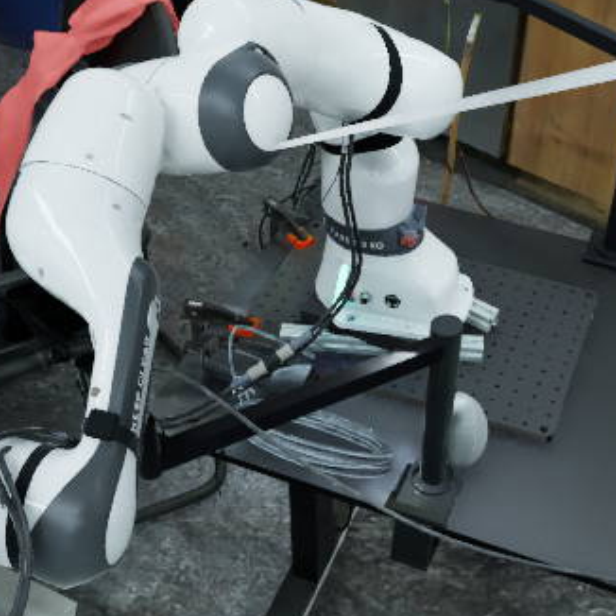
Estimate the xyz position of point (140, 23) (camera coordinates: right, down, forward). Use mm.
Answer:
(-277, -474, 1809)

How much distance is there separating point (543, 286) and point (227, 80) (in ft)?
2.508

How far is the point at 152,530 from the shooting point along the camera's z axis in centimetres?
217.0

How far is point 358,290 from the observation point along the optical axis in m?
1.414

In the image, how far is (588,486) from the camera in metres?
1.306

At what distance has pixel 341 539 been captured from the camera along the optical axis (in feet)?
6.726

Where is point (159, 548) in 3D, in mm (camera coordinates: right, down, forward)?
(-290, 473, 2136)

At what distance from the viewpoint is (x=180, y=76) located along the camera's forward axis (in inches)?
38.10

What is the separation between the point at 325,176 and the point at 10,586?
25.77 inches

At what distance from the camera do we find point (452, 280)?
1416 mm

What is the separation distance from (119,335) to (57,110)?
202 millimetres

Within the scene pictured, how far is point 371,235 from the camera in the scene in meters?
1.363

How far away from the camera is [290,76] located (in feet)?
3.542

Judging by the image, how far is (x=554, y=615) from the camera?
2.015 m

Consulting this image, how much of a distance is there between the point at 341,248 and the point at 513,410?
1.004ft

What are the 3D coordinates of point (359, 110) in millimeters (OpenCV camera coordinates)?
(58, -218, 1183)
